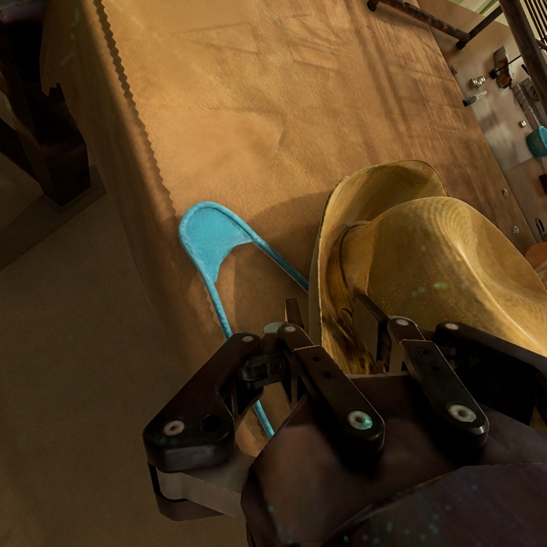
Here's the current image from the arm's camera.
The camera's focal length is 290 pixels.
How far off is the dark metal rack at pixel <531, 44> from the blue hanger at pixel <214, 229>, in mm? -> around 403mm
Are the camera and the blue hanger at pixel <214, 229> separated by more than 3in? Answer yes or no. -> yes
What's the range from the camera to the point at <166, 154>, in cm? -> around 23.7cm
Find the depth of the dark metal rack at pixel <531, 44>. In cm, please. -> around 31.0cm
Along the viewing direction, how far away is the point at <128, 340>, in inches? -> around 34.2in
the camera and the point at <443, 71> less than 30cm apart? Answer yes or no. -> no
